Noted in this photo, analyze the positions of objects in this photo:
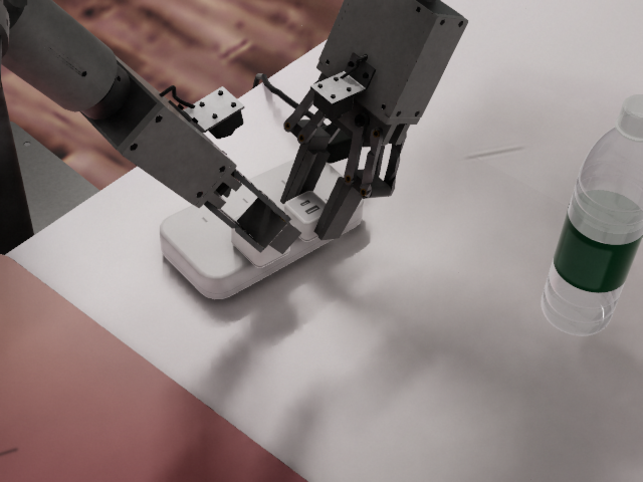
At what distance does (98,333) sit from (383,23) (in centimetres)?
33.7

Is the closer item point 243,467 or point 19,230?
point 243,467

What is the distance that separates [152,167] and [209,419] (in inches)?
9.09

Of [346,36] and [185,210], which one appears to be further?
[185,210]

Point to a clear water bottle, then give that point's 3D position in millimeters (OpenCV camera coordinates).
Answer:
(573,276), at (200, 28, 829)

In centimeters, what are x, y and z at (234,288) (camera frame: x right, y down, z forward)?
(-7.3, 4.0, 88.0)

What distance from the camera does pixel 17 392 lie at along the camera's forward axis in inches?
31.79

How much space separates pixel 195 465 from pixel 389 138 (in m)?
0.29

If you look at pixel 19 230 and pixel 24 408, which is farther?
pixel 19 230

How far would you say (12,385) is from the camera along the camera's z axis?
0.81 m

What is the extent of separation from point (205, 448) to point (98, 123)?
267 millimetres

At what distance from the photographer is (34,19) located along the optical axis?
22.29 inches

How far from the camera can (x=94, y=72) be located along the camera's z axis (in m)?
0.61

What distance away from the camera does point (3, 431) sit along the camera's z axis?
782mm

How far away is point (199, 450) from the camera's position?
0.78m

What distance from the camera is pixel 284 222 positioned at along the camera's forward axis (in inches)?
29.22

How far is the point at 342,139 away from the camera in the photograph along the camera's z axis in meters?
0.96

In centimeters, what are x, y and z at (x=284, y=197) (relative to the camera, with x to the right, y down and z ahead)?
(-3.2, -3.8, 90.7)
